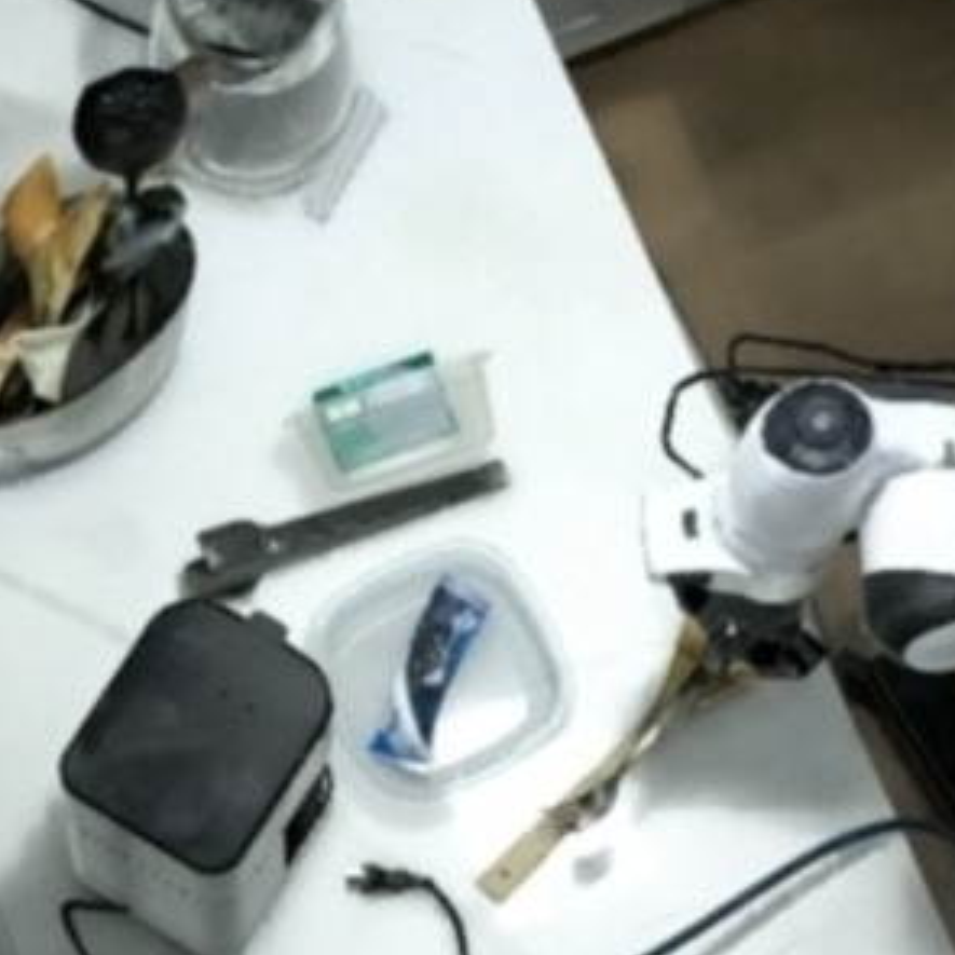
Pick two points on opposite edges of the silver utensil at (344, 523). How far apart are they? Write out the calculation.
Real span ≈ 23.9 cm
Endpoints: (186, 576), (504, 470)
Apparent span = √((504 − 186)² + (576 − 470)²) = 335 px
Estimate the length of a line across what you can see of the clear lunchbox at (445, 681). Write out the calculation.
Real span ≈ 17.1 cm
Endpoints: (386, 563), (493, 776)
Apparent span = √((493 − 386)² + (776 − 563)²) = 238 px
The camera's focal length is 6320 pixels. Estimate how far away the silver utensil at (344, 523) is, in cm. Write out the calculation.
Distance from the camera = focal length × real span ÷ apparent span = 6320 × 23.9 ÷ 335 = 450.9 cm
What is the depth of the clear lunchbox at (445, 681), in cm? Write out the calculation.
Distance from the camera = focal length × real span ÷ apparent span = 6320 × 17.1 ÷ 238 = 454.1 cm
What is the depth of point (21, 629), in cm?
448.8
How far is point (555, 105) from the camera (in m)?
4.617
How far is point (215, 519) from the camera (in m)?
4.515
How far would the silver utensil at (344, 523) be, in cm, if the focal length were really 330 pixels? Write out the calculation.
Distance from the camera = focal length × real span ÷ apparent span = 330 × 23.9 ÷ 335 = 23.5 cm
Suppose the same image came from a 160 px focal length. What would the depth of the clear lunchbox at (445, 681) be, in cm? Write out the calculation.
Distance from the camera = focal length × real span ÷ apparent span = 160 × 17.1 ÷ 238 = 11.5 cm
